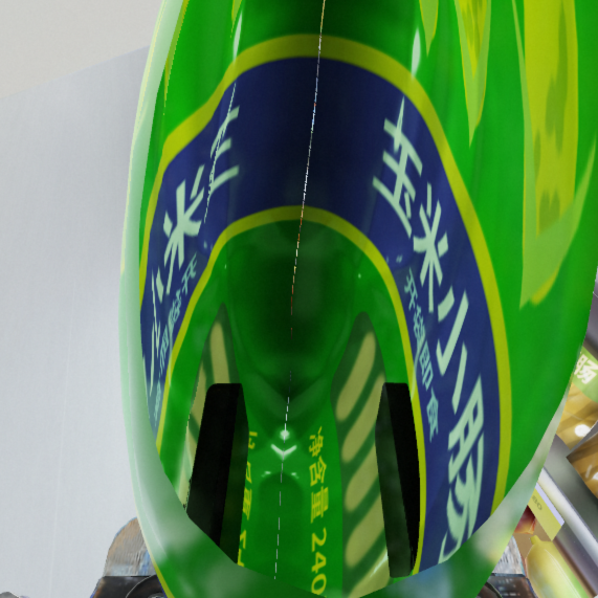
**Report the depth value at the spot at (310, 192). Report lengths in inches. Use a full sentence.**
The spot at (310, 192) is at a depth of 5.2 in.

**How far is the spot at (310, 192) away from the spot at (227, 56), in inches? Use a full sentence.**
Measured in 3D, the distance from the spot at (310, 192) to the spot at (227, 56) is 2.0 in.

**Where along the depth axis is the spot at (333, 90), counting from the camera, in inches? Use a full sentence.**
In camera coordinates, the spot at (333, 90) has a depth of 4.5 in.

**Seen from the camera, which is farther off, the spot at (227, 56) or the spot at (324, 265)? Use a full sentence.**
In terms of distance to the camera, between the spot at (227, 56) and the spot at (324, 265) the larger belongs to the spot at (324, 265).

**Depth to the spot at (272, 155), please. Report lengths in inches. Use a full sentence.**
The depth of the spot at (272, 155) is 4.8 in.

